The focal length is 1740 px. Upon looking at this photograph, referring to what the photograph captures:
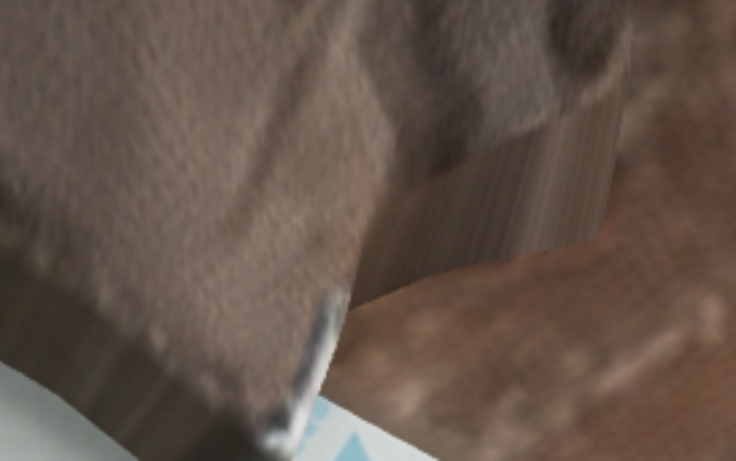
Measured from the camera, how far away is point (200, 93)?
20.1cm

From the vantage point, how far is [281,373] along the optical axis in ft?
0.723

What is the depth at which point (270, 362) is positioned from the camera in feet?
0.716

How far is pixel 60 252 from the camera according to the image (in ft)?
0.663

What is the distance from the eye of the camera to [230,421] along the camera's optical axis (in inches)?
8.64

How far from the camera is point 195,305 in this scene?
0.210 meters

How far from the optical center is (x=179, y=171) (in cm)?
20.3

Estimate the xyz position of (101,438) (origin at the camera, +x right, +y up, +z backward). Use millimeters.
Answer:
(-39, -30, -249)

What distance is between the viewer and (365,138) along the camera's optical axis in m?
0.219

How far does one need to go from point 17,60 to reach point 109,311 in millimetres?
33

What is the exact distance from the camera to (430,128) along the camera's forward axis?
0.732 ft

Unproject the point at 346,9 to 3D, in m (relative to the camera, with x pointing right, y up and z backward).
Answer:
(-0.003, 0.026, -0.208)

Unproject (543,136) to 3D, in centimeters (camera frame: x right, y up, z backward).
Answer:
(2.3, 1.3, -23.5)
